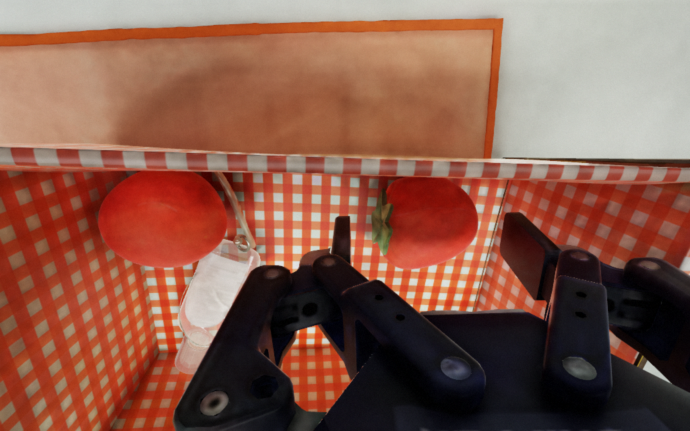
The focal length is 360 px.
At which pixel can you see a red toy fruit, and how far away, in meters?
[421,224], 0.157 meters

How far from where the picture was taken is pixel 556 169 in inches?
4.36

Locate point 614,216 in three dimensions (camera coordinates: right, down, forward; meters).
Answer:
(0.114, 0.000, 0.151)

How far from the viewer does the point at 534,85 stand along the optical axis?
200 millimetres

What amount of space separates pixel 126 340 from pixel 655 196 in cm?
26.0

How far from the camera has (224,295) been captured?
0.199 meters

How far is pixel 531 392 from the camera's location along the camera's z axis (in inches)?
2.97

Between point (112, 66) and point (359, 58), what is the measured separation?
0.397 ft

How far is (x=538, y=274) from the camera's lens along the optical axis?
0.436 ft

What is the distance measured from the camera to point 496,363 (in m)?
0.083

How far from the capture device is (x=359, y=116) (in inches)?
7.69

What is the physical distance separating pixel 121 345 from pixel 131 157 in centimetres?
14.8

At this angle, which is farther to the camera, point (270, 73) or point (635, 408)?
point (270, 73)

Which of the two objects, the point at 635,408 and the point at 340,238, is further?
the point at 340,238

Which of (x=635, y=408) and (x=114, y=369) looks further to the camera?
(x=114, y=369)

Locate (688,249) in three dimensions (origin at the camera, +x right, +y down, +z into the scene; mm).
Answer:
(123, 12, 128)

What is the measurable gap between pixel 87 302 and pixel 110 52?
119 mm

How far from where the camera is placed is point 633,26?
0.633 ft
